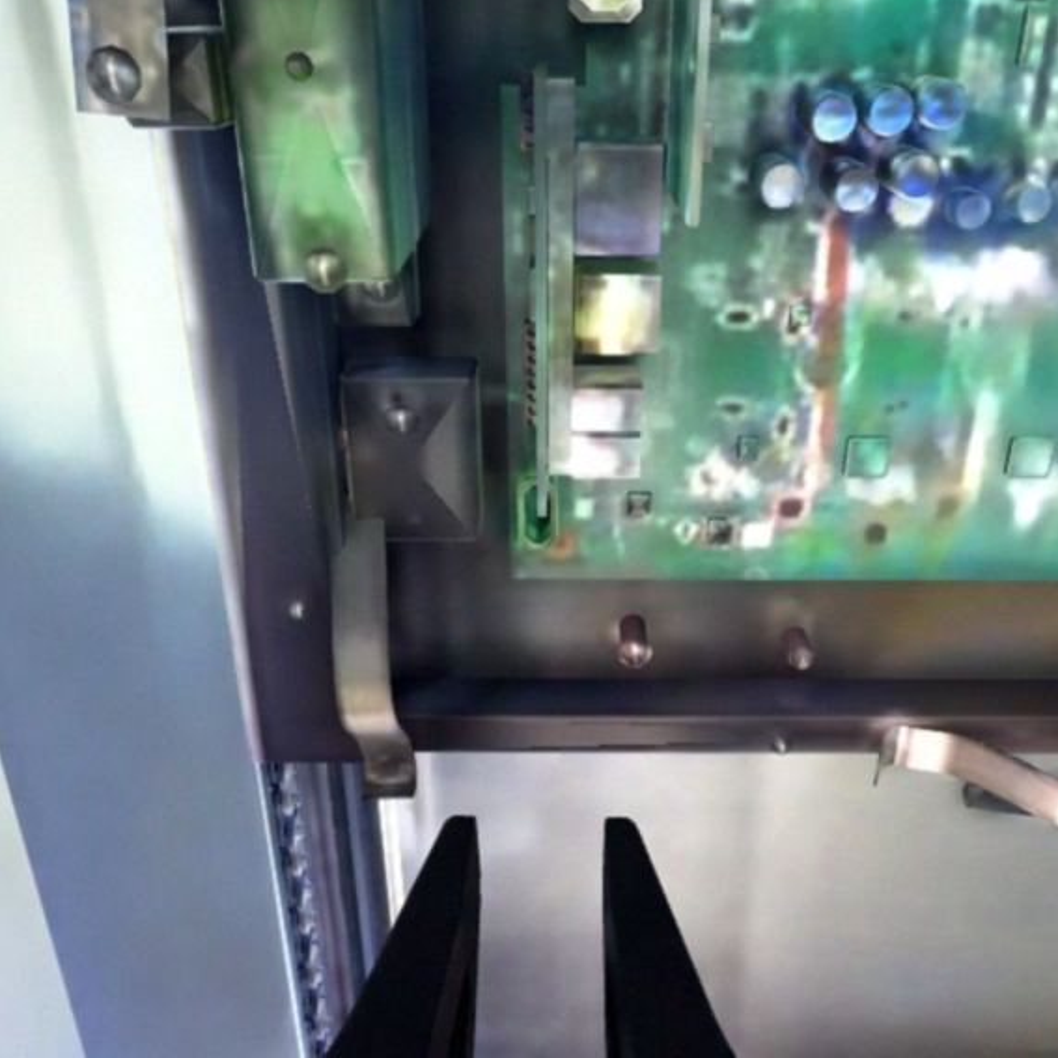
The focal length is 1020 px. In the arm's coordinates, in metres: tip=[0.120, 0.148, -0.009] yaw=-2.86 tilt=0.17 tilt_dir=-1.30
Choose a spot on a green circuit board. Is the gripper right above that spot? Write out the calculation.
Green circuit board: pixel (682, 125)
Spot straight below the gripper: (549, 511)
Gap right in the image ≈ 0.021 m
Gap up in the image ≈ 0.074 m
Image right, in the arm's axes = (cos(yaw), sin(yaw)) = (cos(-2.86), sin(-2.86)) = (-0.961, -0.278)
Image up, in the arm's axes = (-sin(yaw), cos(yaw)) = (0.278, -0.961)
Move = gap right * image right + gap up * image up = 0.021 * (-0.961, -0.278) + 0.074 * (0.278, -0.961) = (0.000, -0.077) m
New position = tip + move = (0.120, 0.148) + (0.000, -0.077) = (0.120, 0.071) m
Length of the move = sqrt(0.000^2 + (-0.077)^2) = 0.077 m
Lined up (within 0.02 m)? 0.077 >= 0.02, so no
